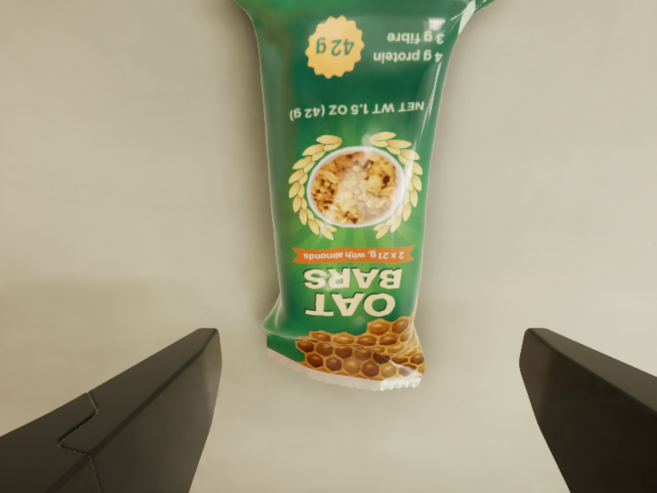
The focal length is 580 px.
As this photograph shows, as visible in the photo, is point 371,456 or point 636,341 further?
point 371,456

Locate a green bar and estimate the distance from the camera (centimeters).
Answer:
(346, 163), 12.8 centimeters

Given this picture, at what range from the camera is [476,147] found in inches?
5.98

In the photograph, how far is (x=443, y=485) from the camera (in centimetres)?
26.7

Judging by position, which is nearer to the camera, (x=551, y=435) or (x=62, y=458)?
(x=62, y=458)

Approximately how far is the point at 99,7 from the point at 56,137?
4.1 cm

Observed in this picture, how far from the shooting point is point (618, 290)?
18.1cm

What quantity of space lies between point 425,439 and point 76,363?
0.145 m

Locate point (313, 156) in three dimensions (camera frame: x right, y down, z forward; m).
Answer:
(-0.003, -0.020, 0.129)

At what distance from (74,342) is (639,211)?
0.647 feet

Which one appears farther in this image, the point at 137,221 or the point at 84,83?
the point at 137,221

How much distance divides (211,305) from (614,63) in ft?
0.459

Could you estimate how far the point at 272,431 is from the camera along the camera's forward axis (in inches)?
9.75

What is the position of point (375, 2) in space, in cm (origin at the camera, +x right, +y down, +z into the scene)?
(0.9, -4.8, 11.3)

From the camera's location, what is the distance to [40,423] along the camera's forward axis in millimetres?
75

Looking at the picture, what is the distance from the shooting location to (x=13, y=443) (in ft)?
0.228

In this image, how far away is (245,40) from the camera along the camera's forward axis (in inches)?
5.43

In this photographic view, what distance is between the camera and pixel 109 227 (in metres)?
0.179
